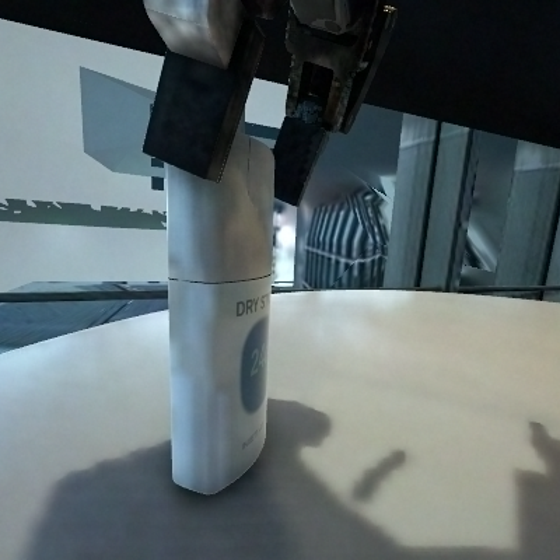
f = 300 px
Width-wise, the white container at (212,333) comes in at 0.036 m.
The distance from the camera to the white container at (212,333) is 0.091 m.
